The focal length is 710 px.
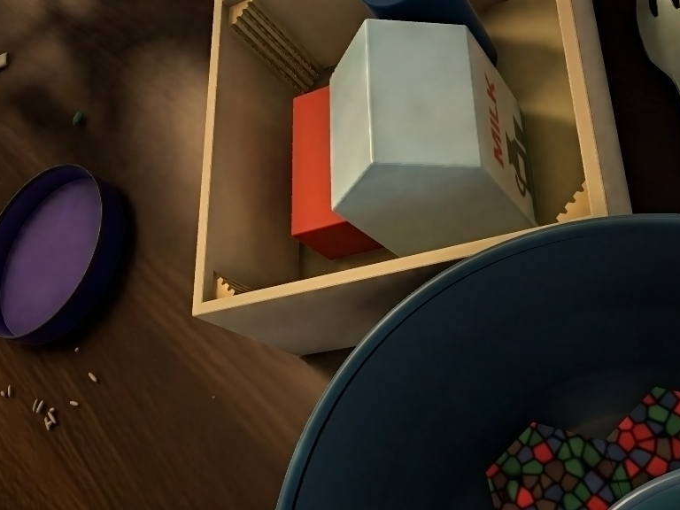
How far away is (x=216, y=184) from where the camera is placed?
250 millimetres

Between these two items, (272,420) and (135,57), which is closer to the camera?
(272,420)

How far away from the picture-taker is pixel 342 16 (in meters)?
0.286

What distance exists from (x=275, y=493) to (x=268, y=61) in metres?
0.172

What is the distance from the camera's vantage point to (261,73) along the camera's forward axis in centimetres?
29.2

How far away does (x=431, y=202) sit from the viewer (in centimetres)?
21.2

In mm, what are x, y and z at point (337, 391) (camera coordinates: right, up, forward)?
(-1, -36, 189)

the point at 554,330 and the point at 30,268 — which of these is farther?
the point at 30,268

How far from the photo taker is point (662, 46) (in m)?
0.229

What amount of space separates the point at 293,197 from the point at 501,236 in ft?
0.329

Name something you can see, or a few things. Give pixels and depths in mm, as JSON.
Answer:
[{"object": "purple lid", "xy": [59, 285], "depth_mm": 362}, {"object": "milk carton", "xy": [453, 176], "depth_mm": 198}]

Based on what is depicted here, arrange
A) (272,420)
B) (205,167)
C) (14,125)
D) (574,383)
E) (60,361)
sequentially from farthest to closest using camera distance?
1. (14,125)
2. (60,361)
3. (272,420)
4. (205,167)
5. (574,383)

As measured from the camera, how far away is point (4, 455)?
13.65 inches

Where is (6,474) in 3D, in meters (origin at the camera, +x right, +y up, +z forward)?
(-0.158, -0.104, 0.342)

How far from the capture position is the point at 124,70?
404 millimetres

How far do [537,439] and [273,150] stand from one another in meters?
0.151

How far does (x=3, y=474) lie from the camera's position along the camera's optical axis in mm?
343

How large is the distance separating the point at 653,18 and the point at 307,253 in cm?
15.1
